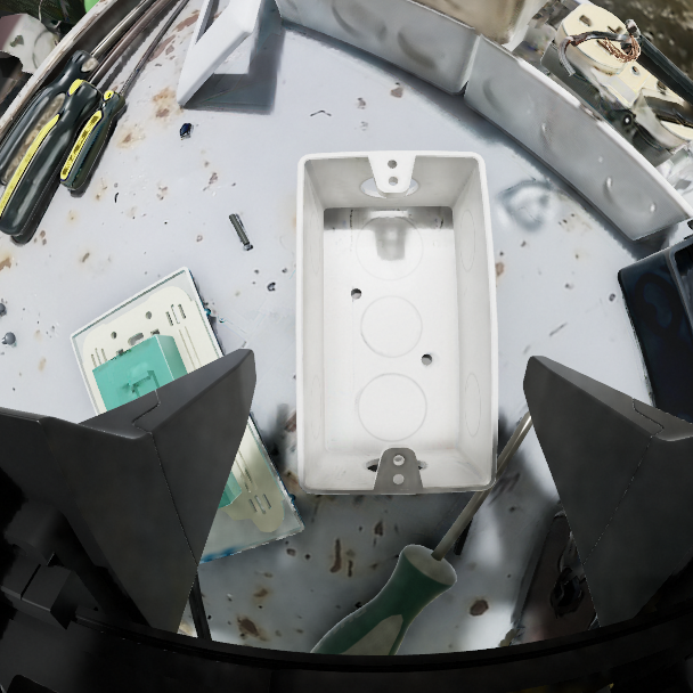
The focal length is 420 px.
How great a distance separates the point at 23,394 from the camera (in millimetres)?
179

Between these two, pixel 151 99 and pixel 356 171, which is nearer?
pixel 356 171

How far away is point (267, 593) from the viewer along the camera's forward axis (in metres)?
0.170

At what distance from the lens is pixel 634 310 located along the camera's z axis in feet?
0.509

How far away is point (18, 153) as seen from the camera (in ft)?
0.539

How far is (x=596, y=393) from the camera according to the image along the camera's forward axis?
0.080 m

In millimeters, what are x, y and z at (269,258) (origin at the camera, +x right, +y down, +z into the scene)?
(-32, -37, 173)

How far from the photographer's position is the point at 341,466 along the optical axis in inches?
5.66

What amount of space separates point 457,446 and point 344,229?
0.324 ft

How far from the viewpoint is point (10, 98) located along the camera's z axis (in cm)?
65.2

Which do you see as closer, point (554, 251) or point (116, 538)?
point (116, 538)

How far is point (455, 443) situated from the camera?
163 mm

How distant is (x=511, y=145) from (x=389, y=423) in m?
0.134

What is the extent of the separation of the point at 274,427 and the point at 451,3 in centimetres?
18.0

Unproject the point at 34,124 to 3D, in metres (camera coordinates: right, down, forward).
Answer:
(-0.171, -0.118, 0.163)

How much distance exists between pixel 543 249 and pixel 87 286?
8.35 inches

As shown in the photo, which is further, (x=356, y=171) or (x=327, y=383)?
(x=327, y=383)
